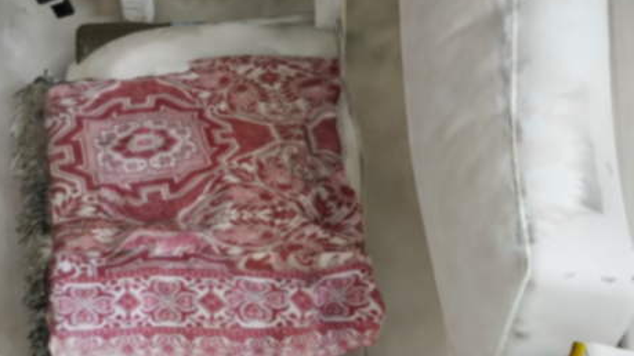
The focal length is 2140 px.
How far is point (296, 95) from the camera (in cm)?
237.5
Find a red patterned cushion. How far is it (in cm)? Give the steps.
Pixel: (187, 273)
Edges: (27, 247), (354, 193)
Apparent span = √((354 - 27)² + (247 - 193)²) = 331 px
Actual span ≈ 35.7 cm
Distance from the camera = focal length · actual span / apparent span = 2140 · 35.7 / 331 = 230.8 cm
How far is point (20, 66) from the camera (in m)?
2.498
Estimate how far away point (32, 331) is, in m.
2.255
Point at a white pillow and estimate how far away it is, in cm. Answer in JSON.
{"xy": [163, 53], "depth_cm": 241.3}
